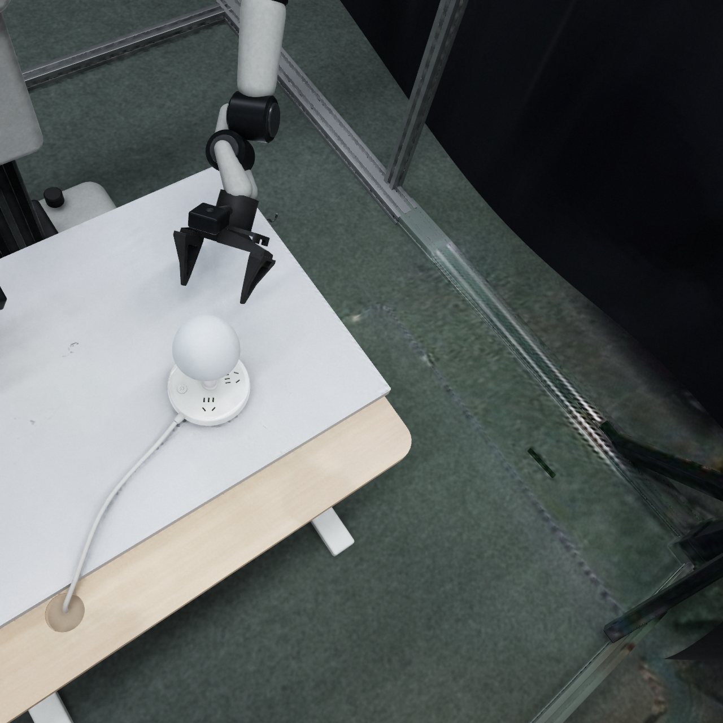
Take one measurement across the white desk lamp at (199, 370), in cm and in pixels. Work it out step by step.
Real size ≈ 11.0 cm
Endpoints: (171, 370), (246, 370)
Size in the image = 246 − 171 = 75 px
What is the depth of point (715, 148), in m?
1.512
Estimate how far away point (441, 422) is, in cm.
185.5
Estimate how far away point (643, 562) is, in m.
1.795
